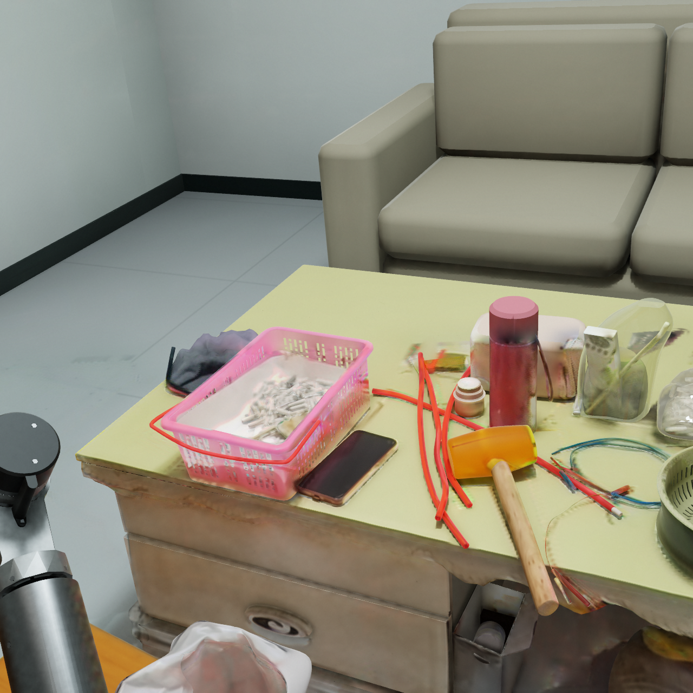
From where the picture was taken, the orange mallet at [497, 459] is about 125 centimeters away.
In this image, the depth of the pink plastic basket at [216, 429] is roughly 138 centimeters.
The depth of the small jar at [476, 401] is 141 centimeters.
